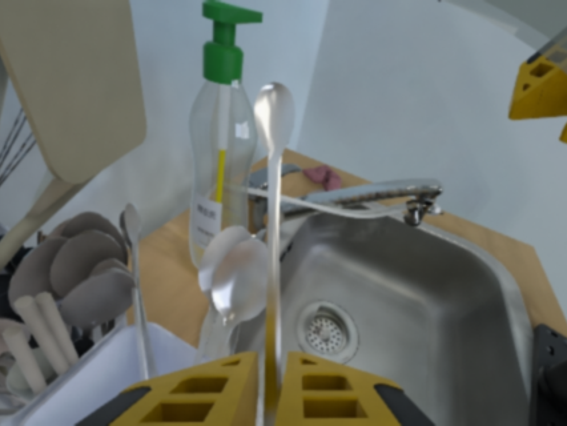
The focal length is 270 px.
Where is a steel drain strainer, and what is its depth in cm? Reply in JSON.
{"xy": [322, 328], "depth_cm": 50.0}
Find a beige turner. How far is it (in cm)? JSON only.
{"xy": [85, 100], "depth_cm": 12.9}
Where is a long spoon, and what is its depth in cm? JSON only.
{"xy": [269, 108], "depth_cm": 9.3}
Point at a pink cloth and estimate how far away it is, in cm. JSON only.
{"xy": [325, 176], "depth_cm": 57.9}
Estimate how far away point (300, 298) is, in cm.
53.1
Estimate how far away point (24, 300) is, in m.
0.103
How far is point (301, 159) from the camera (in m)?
0.660
